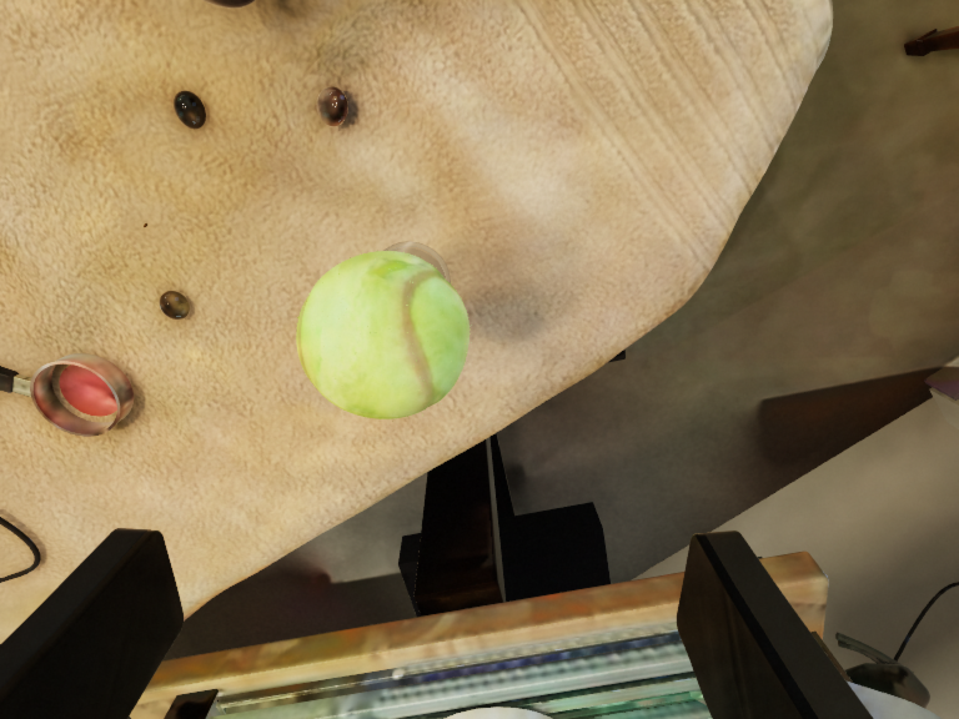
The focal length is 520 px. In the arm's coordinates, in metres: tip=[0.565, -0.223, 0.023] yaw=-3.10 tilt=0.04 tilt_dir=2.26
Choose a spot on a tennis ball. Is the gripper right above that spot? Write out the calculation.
Tennis ball: pixel (386, 336)
Going straight down, the gripper lands at: (449, 350)
Offset right in the picture ≈ -0.020 m
Offset up in the picture ≈ 0.010 m
Picture right, in the arm's axes = (cos(yaw), sin(yaw)) = (cos(-3.10), sin(-3.10)) = (-0.999, -0.042)
Picture up, in the arm's axes = (-sin(yaw), cos(yaw)) = (0.042, -0.999)
Move = offset right × picture right + offset up × picture up = -0.020 × (-0.999, -0.042) + 0.010 × (0.042, -0.999) = (0.020, -0.009) m
Target = tip + move = (0.565, -0.223) + (0.020, -0.009) = (0.585, -0.232) m
Length of the move = √(0.020² + (-0.009)²) = 0.022 m
Lined up (within 0.02 m)? 0.022 ≥ 0.02, so no
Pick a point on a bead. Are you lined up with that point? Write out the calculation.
Bead: pixel (330, 106)
Going straight down, the gripper lands at: (449, 350)
Offset right in the picture ≈ -0.054 m
Offset up in the picture ≈ 0.081 m
Picture right, in the arm's axes = (cos(yaw), sin(yaw)) = (cos(-3.10), sin(-3.10)) = (-0.999, -0.042)
Picture up, in the arm's axes = (-sin(yaw), cos(yaw)) = (0.042, -0.999)
Move = offset right × picture right + offset up × picture up = -0.054 × (-0.999, -0.042) + 0.081 × (0.042, -0.999) = (0.057, -0.079) m
Target = tip + move = (0.565, -0.223) + (0.057, -0.079) = (0.622, -0.302) m
Length of the move = √(0.057² + (-0.079)²) = 0.097 m
Lined up (within 0.02 m)? 0.097 ≥ 0.02, so no
